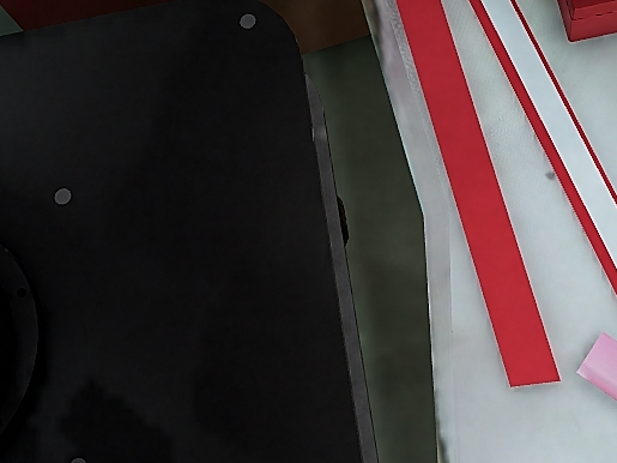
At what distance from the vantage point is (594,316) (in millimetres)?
333

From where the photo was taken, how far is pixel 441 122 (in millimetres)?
360

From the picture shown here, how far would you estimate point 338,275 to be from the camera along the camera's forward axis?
2.730 feet

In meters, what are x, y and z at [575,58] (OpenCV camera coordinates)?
(0.094, -0.061, 0.361)

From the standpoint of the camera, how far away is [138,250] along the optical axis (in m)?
0.765

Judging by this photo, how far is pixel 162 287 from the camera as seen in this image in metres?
0.753

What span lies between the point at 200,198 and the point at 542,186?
447 mm

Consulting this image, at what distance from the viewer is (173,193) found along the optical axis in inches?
30.45

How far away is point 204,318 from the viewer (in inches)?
29.13

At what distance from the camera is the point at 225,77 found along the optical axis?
2.608 feet

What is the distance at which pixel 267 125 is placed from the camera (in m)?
0.776

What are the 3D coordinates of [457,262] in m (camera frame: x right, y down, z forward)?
(0.049, 0.010, 0.347)

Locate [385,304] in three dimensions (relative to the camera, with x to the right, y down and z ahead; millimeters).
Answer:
(81, 76, 1110)

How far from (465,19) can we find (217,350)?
40.8 cm
